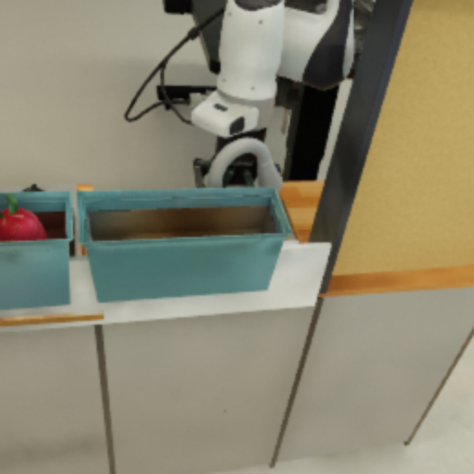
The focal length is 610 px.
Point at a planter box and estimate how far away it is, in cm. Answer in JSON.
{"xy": [226, 243], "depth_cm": 77.4}
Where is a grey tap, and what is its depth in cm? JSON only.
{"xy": [274, 181], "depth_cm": 89.0}
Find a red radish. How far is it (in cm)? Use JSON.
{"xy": [22, 225], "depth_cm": 71.7}
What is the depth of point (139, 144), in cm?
211.1
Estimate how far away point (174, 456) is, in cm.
121.8
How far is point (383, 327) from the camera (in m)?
1.08
